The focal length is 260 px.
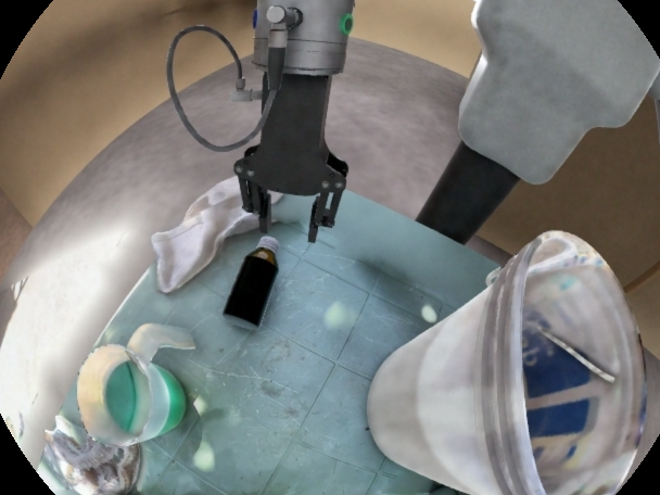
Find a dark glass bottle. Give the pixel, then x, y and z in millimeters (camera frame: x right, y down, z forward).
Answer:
(257, 290), at (-84, 50, 288)

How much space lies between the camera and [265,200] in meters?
0.225

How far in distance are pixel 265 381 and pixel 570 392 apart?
344mm

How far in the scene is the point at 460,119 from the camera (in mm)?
315

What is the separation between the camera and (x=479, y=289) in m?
0.383

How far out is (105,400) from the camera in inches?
6.95

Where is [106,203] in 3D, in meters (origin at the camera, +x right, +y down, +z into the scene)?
(-1.465, -0.285, 1.233)

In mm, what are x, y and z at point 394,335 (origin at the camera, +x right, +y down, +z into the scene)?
(86, 119, 325)

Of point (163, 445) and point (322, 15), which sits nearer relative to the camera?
point (322, 15)

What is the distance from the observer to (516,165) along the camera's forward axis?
0.972ft

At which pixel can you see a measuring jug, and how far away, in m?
[127, 375], 0.201 m

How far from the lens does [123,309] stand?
0.282 metres

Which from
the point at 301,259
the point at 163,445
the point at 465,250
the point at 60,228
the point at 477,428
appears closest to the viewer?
the point at 477,428

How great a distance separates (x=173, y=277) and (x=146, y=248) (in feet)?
3.684

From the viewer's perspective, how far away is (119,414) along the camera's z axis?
0.574 feet

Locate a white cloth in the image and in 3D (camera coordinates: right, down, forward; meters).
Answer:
(205,241), at (-0.174, -0.008, 0.333)

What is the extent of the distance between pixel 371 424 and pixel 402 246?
0.271 meters

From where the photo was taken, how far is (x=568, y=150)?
233 mm

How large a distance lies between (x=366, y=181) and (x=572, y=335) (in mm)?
1512

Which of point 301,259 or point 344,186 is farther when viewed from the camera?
point 301,259
